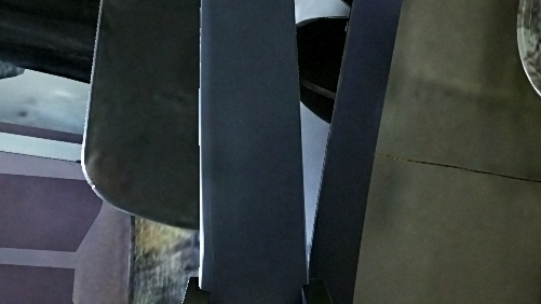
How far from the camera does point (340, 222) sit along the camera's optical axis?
22.9 cm

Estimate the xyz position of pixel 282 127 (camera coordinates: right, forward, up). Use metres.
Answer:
(0.004, 0.202, 0.008)

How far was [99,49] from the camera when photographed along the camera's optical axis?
0.862m

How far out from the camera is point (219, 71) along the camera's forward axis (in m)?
0.203

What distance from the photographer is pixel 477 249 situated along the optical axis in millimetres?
256

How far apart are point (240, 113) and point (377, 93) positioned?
5.8 centimetres

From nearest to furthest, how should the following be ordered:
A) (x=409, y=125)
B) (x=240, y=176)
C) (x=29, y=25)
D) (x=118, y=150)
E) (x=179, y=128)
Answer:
(x=240, y=176) → (x=409, y=125) → (x=118, y=150) → (x=179, y=128) → (x=29, y=25)

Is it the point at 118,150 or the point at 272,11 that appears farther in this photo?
the point at 118,150

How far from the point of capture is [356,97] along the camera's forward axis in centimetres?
22.9

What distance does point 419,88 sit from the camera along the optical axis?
9.45 inches

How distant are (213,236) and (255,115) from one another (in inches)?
1.62

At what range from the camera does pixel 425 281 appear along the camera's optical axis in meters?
0.246

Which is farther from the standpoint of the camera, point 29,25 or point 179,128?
point 29,25

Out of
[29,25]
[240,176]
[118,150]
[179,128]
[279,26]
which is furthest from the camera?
[29,25]

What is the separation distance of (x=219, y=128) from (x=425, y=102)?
0.087 m

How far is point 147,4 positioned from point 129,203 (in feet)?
0.934

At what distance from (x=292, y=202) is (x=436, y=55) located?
8.9 cm

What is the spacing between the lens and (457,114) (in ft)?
0.814

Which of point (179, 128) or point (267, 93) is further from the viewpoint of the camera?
point (179, 128)

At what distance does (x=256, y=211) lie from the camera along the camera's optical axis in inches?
7.47

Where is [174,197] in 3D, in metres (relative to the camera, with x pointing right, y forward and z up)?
(-0.137, 0.922, -0.066)

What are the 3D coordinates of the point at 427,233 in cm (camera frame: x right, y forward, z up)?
(5.9, 24.5, -3.1)
